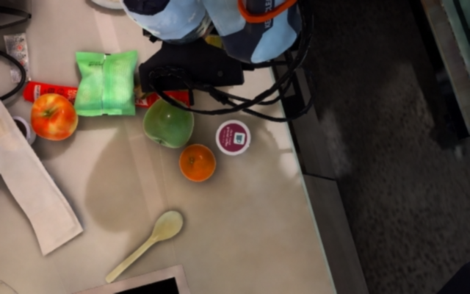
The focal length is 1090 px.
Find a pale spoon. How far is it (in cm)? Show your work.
Position in the image: (175, 223)
Edges: (117, 276), (179, 213)
Size in pixels = sqrt((179 - 117)^2 + (276 - 213)^2) = 88 px
True size ≈ 13.2 cm
Distance = focal length * true size / size in pixels = 1090 * 13.2 / 88 = 163.5 cm
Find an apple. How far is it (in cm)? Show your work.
Position in the image: (51, 126)
Edges: (30, 116), (77, 116)
Size in pixels = 77 - 30 = 47 px
True size ≈ 6.8 cm
Distance = focal length * true size / size in pixels = 1090 * 6.8 / 47 = 157.7 cm
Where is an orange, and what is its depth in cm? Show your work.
Position in the image: (197, 157)
Edges: (189, 146), (205, 179)
Size in pixels = sqrt((205 - 189)^2 + (179 - 146)^2) = 37 px
True size ≈ 5.3 cm
Distance = focal length * true size / size in pixels = 1090 * 5.3 / 37 = 156.1 cm
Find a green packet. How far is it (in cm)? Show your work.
Position in the image: (109, 87)
Edges: (105, 53), (105, 115)
Size in pixels = 115 - 53 = 62 px
True size ≈ 9.6 cm
Distance = focal length * true size / size in pixels = 1090 * 9.6 / 62 = 168.8 cm
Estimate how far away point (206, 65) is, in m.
1.40
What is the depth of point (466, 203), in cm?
237.7
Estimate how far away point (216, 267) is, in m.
1.59
